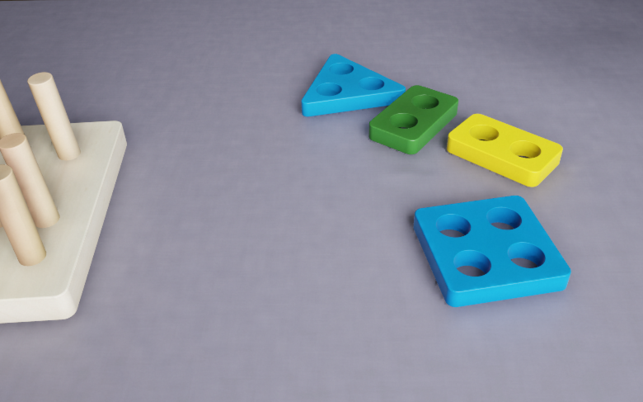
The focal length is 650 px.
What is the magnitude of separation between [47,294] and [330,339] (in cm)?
9.6

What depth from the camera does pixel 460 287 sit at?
0.219 meters

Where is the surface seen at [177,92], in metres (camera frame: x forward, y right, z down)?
(0.340, -0.076, -0.057)

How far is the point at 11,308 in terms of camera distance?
0.711ft

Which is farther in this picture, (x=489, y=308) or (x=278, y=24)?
(x=278, y=24)

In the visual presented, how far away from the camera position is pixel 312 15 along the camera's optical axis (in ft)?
1.342

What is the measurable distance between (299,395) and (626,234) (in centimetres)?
14.1

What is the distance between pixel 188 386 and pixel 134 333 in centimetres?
3.0

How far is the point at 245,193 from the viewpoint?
27.4cm

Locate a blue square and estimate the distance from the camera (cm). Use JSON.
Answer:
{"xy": [456, 291], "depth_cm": 21.8}

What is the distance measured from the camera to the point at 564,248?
0.801 ft

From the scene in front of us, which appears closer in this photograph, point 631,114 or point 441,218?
point 441,218

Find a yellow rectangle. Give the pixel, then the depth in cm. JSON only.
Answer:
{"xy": [462, 140], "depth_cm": 28.4}

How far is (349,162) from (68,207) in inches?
4.70

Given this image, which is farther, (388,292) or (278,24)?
(278,24)

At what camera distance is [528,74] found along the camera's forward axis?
34.5 cm

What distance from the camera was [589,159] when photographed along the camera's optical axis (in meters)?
0.286

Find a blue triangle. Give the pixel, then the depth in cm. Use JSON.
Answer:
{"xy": [349, 82], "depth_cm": 32.5}

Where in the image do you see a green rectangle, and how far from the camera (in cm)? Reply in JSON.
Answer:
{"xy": [407, 111], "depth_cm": 30.4}

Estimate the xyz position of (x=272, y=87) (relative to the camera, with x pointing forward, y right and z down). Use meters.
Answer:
(0.341, -0.026, -0.060)

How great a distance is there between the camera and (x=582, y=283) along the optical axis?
0.757 ft
